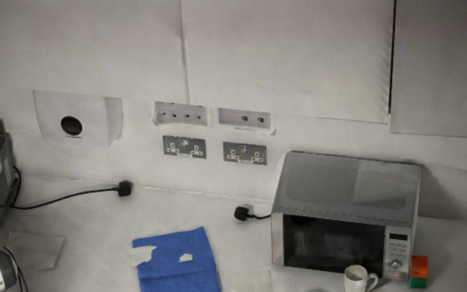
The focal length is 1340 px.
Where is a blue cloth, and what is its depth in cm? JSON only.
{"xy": [188, 280], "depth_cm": 428.8}
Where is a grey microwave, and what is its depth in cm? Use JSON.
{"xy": [323, 234], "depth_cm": 417.4}
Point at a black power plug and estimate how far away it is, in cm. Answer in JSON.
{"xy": [243, 213], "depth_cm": 447.1}
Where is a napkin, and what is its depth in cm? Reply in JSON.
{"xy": [29, 246], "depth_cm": 443.2}
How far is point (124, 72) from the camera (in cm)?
392.6
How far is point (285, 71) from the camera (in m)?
3.804
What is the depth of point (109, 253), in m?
4.405
